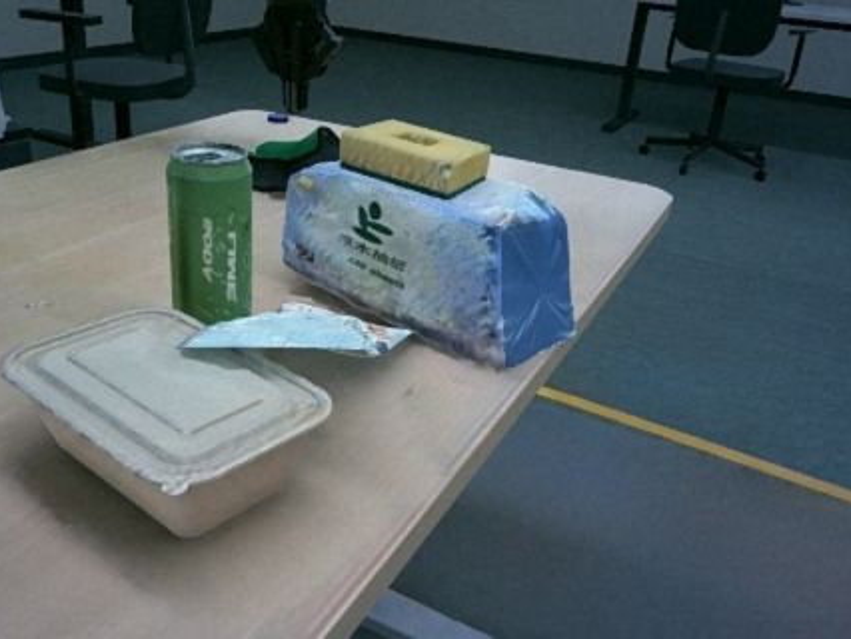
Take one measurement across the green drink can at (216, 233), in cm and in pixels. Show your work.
Physical size ≈ 5.7 cm
Endpoints: (167, 233), (251, 233)
Size in pixels = 251 - 167 = 84 px
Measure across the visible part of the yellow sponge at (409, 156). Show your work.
Physical size ≈ 12.1 cm
Endpoints: (339, 138), (485, 177)
Size in pixels = sqrt((485 - 339)^2 + (177 - 138)^2) = 151 px
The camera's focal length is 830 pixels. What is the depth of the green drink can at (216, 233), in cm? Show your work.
Distance = focal length * physical size / size in pixels = 830 * 5.7 / 84 = 56.3 cm
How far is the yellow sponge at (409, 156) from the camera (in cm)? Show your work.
Distance = focal length * physical size / size in pixels = 830 * 12.1 / 151 = 66.5 cm
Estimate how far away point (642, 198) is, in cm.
105.2
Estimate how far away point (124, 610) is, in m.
0.392
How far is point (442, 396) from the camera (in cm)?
58.6
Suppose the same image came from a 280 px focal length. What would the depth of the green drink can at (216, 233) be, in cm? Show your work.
Distance = focal length * physical size / size in pixels = 280 * 5.7 / 84 = 19.0 cm
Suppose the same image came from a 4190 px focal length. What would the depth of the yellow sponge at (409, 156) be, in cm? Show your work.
Distance = focal length * physical size / size in pixels = 4190 * 12.1 / 151 = 335.8 cm
